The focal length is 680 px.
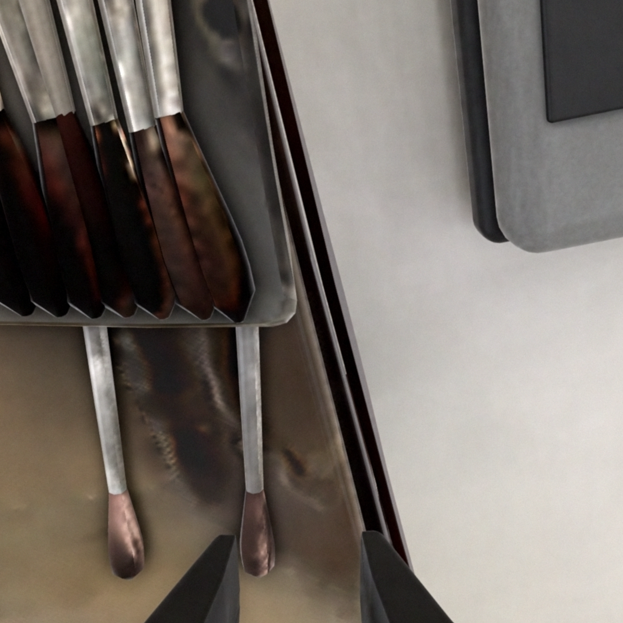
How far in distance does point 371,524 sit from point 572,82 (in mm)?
562

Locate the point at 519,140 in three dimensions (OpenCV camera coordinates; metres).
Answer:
(0.195, -0.161, 0.636)

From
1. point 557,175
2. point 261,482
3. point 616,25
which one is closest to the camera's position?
point 261,482

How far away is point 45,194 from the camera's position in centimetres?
7.6

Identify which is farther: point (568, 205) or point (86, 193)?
point (568, 205)

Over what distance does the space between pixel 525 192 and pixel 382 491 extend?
0.547 metres

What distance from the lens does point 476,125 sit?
0.713 meters

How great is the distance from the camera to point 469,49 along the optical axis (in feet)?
2.243

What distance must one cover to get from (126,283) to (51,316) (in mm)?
13

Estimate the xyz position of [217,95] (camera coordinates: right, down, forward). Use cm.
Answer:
(-1.0, -2.4, 7.5)

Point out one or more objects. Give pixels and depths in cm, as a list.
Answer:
- brown-tipped stick [257,518]: 12.2 cm

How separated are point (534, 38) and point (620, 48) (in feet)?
0.248

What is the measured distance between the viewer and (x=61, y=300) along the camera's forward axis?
0.079m

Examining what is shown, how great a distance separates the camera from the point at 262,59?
11.4 centimetres

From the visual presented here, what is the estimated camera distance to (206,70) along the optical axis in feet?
0.243

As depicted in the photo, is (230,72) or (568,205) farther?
(568,205)

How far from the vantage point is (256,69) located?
7.6 cm

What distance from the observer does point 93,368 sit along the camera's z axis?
109mm
